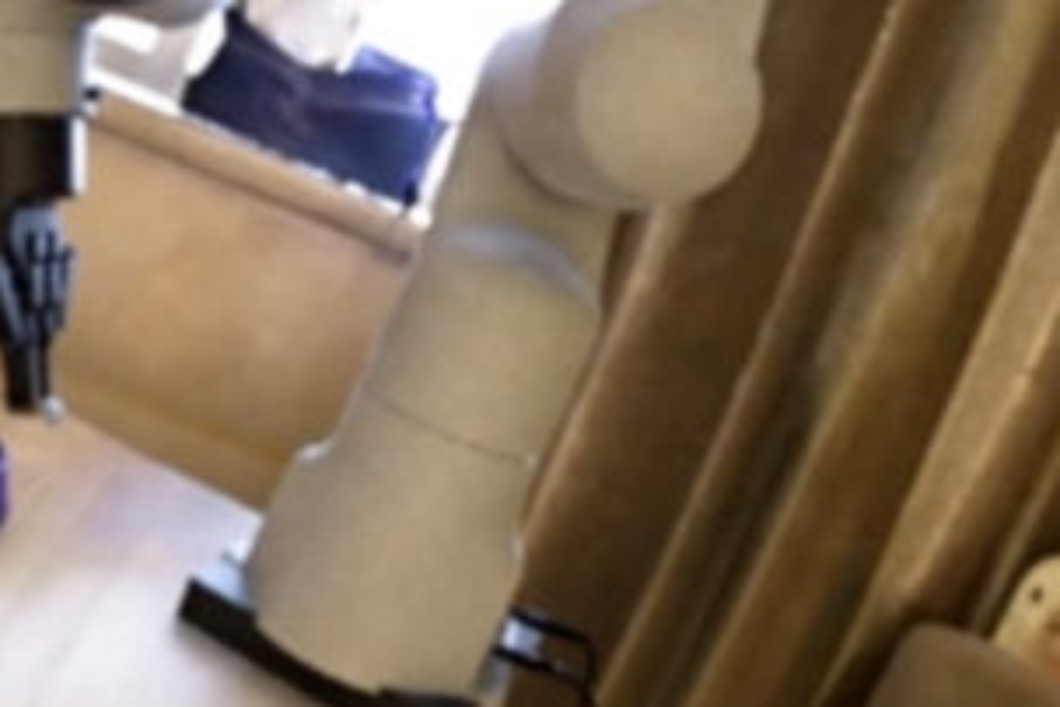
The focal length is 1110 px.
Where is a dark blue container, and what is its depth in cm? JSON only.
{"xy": [292, 106], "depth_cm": 101.1}
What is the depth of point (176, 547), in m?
0.681
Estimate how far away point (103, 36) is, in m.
1.255
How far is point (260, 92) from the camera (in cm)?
100.0
